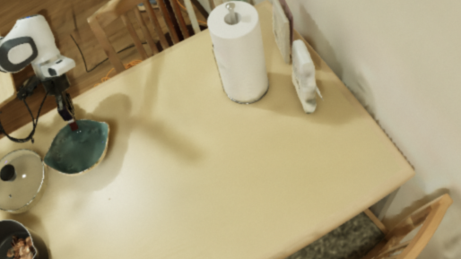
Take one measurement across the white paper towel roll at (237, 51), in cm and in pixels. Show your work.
Real span ≈ 12.0 cm
Opposite edges: (216, 57), (262, 46)
Span in pixels = √((262 − 216)² + (57 − 46)²) = 47 px
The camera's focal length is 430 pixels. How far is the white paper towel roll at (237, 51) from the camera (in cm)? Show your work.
Depth = focal length × real span ÷ span in pixels = 430 × 12.0 ÷ 47 = 109.8 cm
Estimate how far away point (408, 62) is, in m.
0.838
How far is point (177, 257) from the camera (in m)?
1.010
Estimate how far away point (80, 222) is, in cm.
111.5
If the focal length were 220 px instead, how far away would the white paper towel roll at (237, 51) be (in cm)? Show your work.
Depth = focal length × real span ÷ span in pixels = 220 × 12.0 ÷ 47 = 56.2 cm
